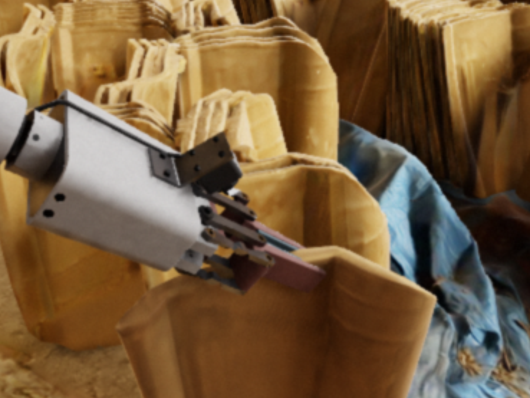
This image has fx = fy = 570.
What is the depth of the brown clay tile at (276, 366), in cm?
44.8
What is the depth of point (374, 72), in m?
1.113
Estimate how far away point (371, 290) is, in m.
0.399
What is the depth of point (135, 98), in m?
0.726
